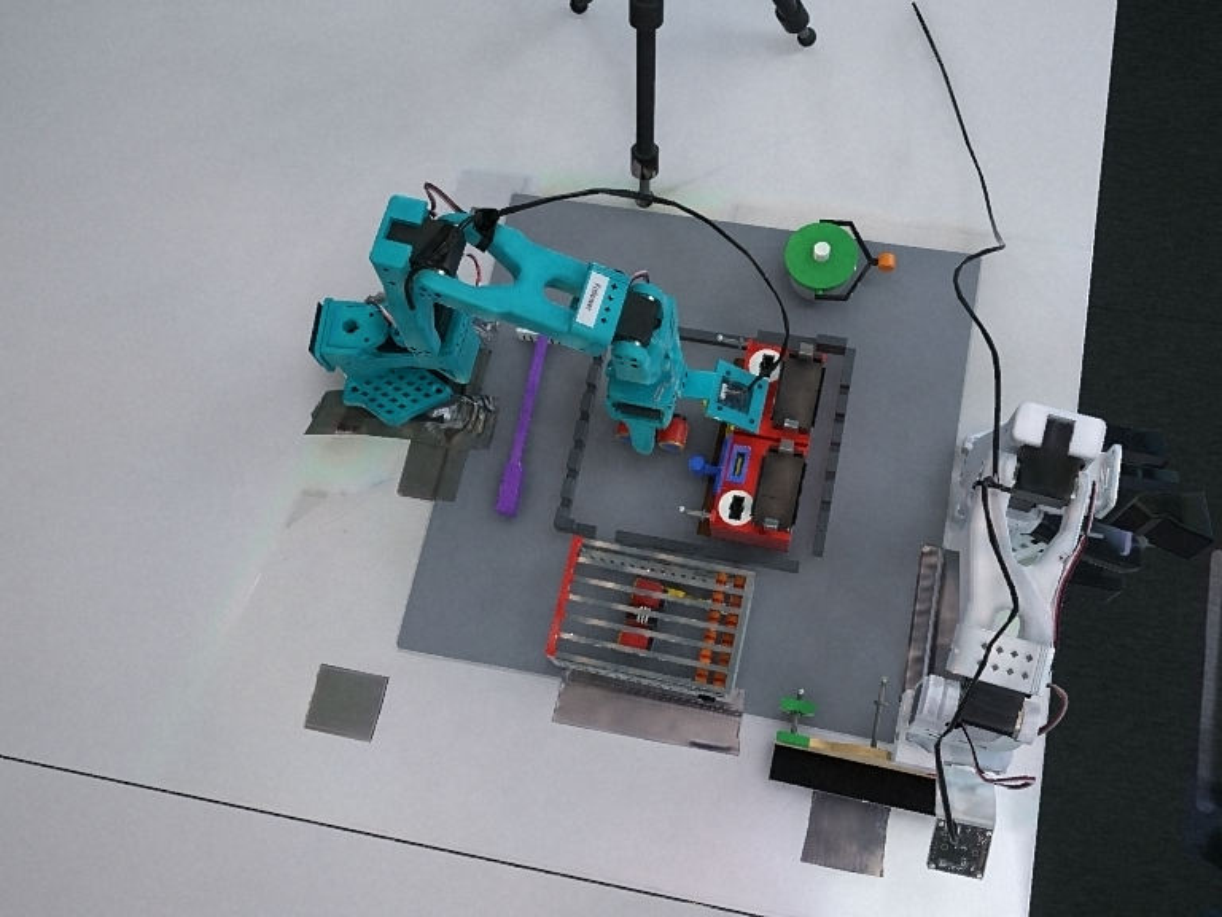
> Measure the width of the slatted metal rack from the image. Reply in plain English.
To fit around the slatted metal rack, the fingers should spread 137 mm.
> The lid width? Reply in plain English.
The real width of the lid is roughly 57 mm.
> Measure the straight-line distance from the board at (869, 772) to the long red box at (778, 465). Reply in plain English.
The real-world distance between the board at (869, 772) and the long red box at (778, 465) is approximately 233 mm.
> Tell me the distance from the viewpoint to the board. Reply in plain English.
The range from the camera to the board is 908 mm.
